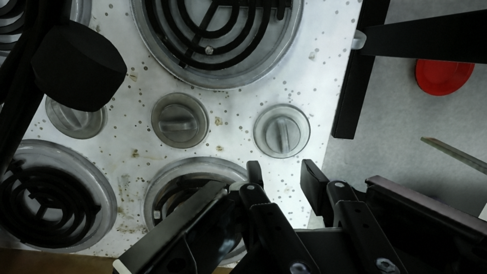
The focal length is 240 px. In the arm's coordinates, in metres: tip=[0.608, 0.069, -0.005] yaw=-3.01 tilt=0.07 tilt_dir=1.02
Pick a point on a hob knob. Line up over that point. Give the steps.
Hob knob: at (281, 134)
Where the gripper would land: (271, 142)
Offset right in the picture ≈ 0.007 m
Offset up in the picture ≈ 0.010 m
Picture right, in the arm's axes = (cos(yaw), sin(yaw)) = (cos(-3.01), sin(-3.01)) = (-0.991, -0.131)
Picture up, in the arm's axes = (-sin(yaw), cos(yaw)) = (0.131, -0.991)
Move = offset right × picture right + offset up × picture up = 0.007 × (-0.991, -0.131) + 0.010 × (0.131, -0.991) = (-0.006, -0.011) m
Goal = tip + move = (0.608, 0.069) + (-0.006, -0.011) = (0.602, 0.058) m
Distance to move = √((-0.006)² + (-0.011)²) = 0.013 m
Already lined up (within 0.02 m)? 0.013 < 0.02, so yes
